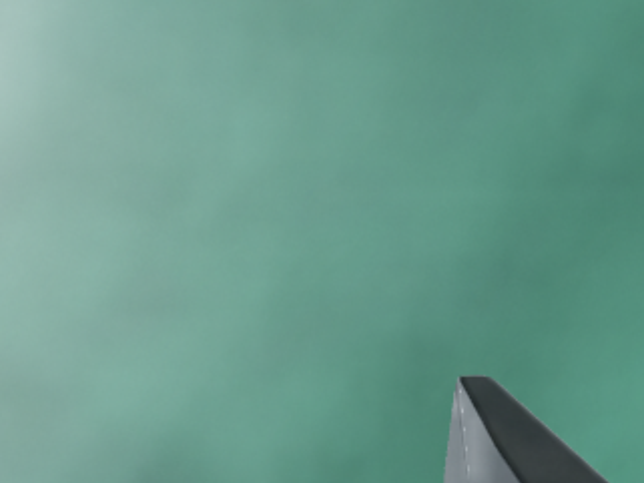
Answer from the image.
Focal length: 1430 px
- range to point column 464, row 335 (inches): 7.8
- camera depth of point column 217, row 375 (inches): 7.8
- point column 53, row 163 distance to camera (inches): 7.2
